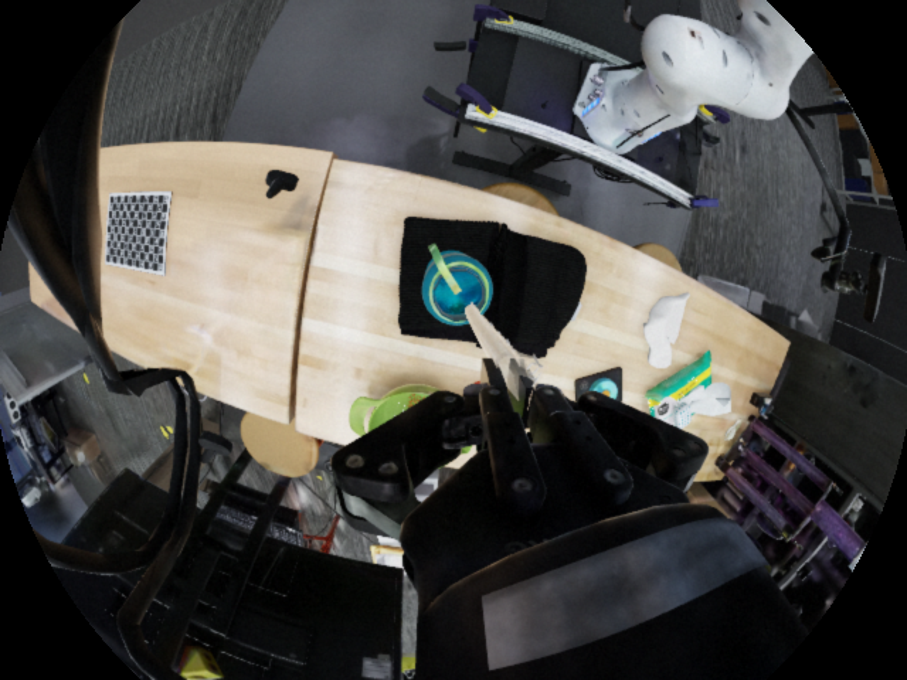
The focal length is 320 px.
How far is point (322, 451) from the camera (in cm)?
165.4
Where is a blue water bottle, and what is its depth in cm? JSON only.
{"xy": [444, 285], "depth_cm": 45.6}
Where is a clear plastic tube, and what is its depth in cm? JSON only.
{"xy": [485, 336], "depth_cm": 20.7}
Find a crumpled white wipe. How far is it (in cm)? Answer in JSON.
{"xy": [656, 336], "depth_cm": 60.2}
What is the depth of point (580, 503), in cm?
7.0
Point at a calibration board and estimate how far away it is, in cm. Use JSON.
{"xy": [128, 237], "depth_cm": 47.3}
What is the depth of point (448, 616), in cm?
3.6
